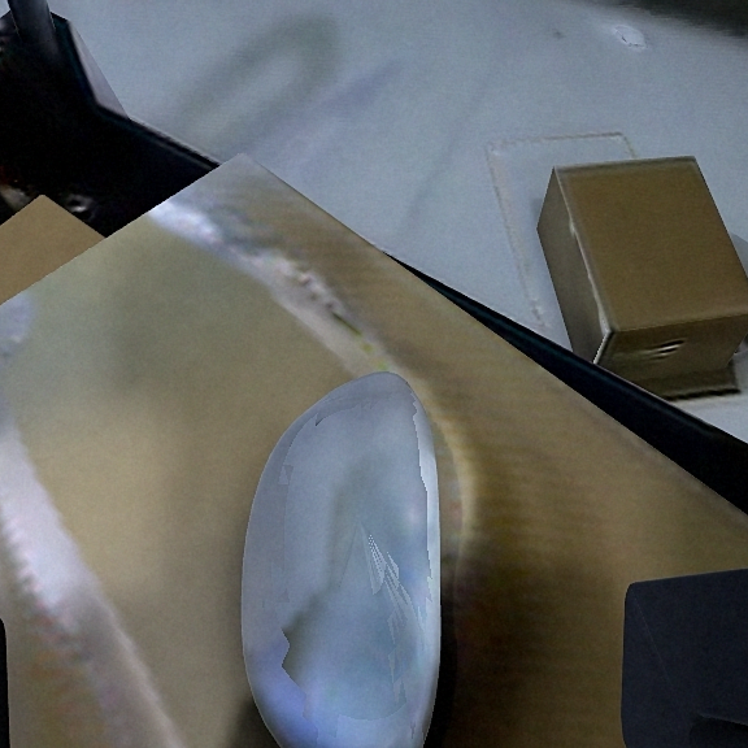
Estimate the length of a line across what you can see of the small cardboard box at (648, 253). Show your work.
Real span ≈ 16.3 cm
Opposite edges: (621, 161), (684, 373)
Span in pixels = √((684 − 621)² + (373 − 161)²) = 221 px
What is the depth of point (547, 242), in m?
0.695
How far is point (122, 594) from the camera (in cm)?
13.1
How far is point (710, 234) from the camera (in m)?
0.625
